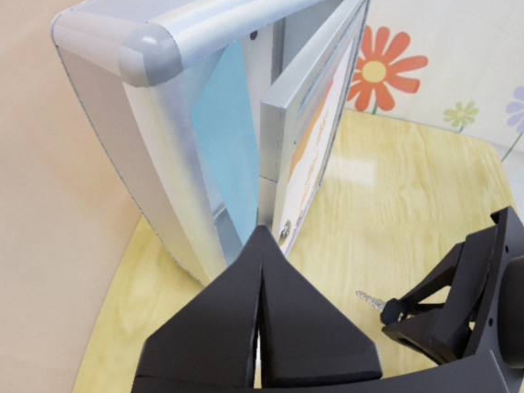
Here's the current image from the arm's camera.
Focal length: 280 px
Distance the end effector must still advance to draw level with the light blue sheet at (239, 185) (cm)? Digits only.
11.6
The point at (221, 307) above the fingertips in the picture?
no
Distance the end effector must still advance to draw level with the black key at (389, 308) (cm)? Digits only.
1.2
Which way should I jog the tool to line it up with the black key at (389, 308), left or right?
right
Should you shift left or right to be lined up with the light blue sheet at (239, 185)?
left
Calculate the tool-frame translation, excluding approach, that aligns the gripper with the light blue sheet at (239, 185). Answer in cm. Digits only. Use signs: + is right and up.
-2.0, -4.7
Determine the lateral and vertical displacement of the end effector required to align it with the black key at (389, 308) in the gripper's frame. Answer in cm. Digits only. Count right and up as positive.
9.0, -8.4
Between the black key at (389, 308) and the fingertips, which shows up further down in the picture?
the black key at (389, 308)
